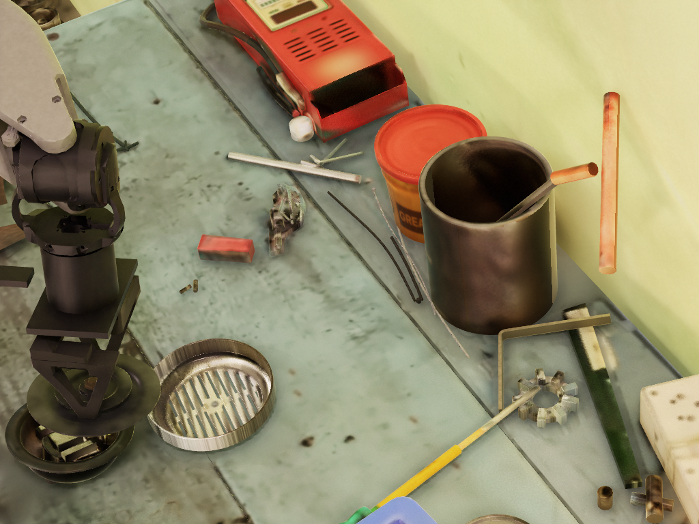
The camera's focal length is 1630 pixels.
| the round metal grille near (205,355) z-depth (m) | 1.48 |
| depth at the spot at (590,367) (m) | 1.42 |
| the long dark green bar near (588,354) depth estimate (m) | 1.44 |
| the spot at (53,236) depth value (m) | 1.25 |
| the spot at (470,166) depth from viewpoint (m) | 1.47 |
